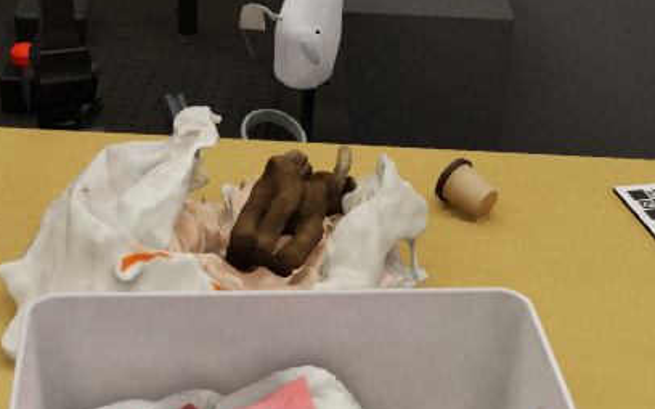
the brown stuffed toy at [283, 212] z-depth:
1.2 meters.
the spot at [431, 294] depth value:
1.0 meters.
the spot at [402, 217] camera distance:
1.2 meters.
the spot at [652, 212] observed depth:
1.5 meters.
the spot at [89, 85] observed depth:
1.6 meters.
